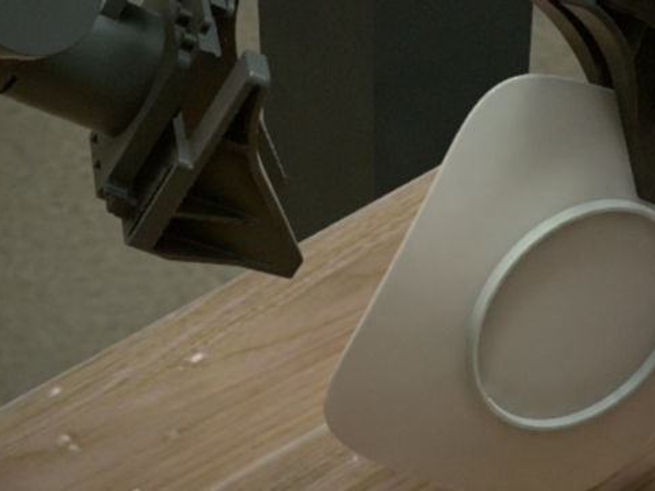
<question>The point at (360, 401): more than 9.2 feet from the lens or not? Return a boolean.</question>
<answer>false</answer>
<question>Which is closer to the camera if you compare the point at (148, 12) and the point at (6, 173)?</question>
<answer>the point at (148, 12)</answer>
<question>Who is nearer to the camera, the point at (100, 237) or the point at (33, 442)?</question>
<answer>the point at (33, 442)</answer>
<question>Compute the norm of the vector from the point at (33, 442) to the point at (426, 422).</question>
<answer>0.8 feet</answer>
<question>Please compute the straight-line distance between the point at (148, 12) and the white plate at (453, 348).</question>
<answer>0.7 feet</answer>
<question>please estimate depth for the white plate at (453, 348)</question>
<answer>4.2 feet</answer>
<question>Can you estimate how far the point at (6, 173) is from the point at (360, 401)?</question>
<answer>4.8 feet</answer>
